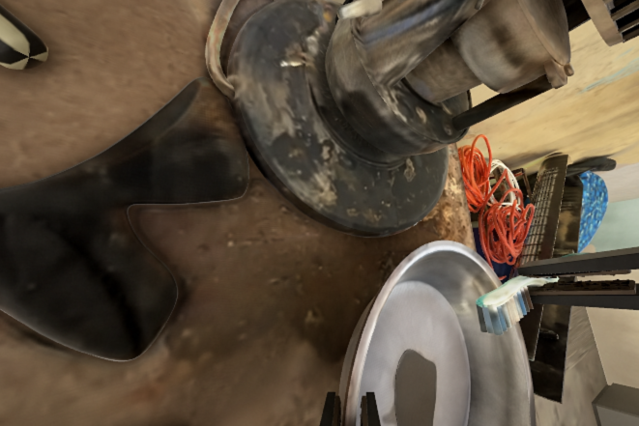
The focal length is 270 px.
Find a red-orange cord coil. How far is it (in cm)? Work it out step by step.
Pixel: (486, 235)
Edge pixels: (479, 212), (528, 228)
Apparent size = √((528 − 479)² + (228 − 212)²) = 52 px
True size ≈ 12.2 cm
Distance from the camera = focal length × true size / apparent size = 270 × 12.2 / 52 = 63.3 cm
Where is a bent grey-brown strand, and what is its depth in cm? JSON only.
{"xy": [228, 90], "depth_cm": 18.3}
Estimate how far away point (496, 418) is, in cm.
20.8
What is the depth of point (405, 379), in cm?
18.3
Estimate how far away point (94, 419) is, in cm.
11.9
